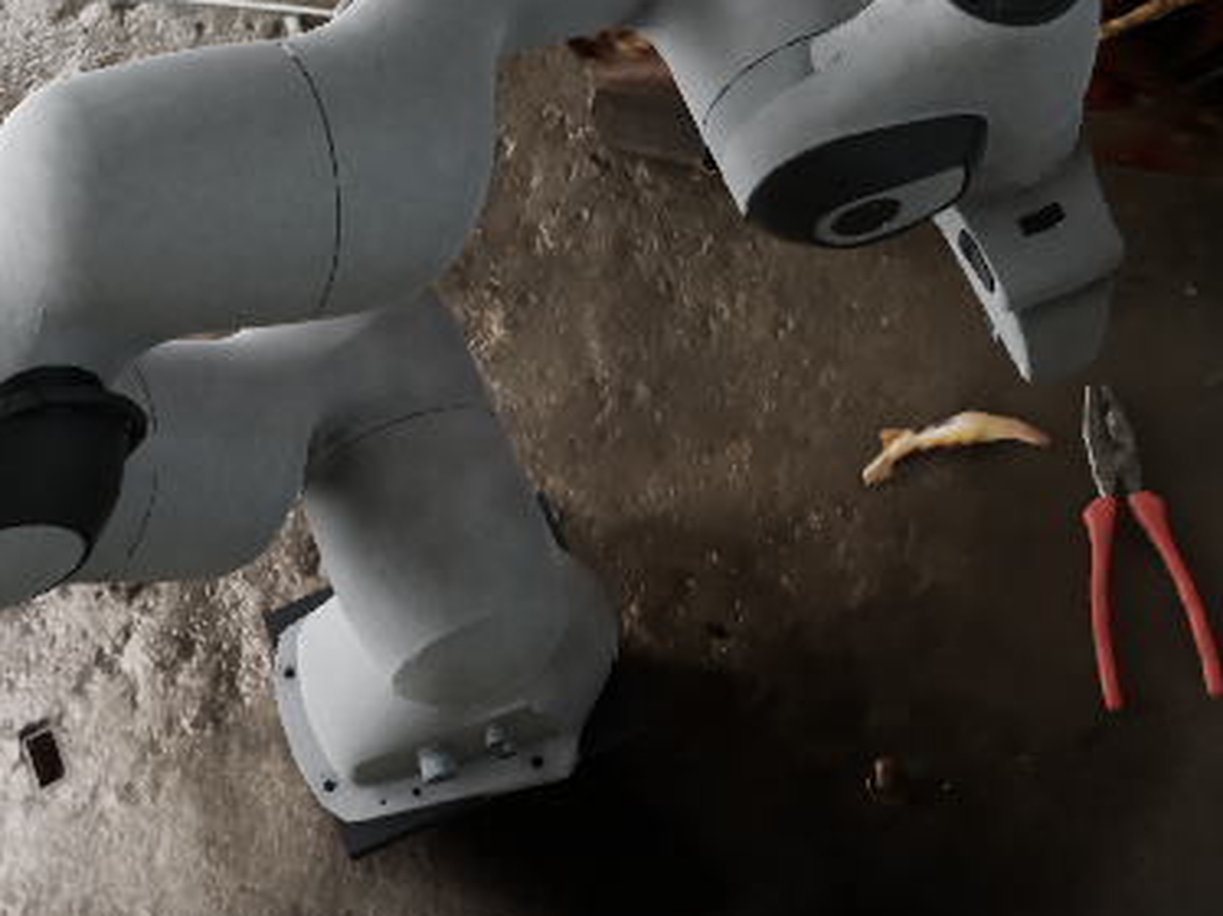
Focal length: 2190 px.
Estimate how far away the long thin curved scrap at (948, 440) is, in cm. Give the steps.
Real size ≈ 10.1 cm
Edges: (873, 459), (1022, 423)
Apparent size = √((1022 - 873)² + (459 - 423)²) = 153 px
Distance from the camera = focal length × real size / apparent size = 2190 × 10.1 / 153 = 144.6 cm
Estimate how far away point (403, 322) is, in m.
1.100
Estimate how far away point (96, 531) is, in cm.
81.1
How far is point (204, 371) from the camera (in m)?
0.984
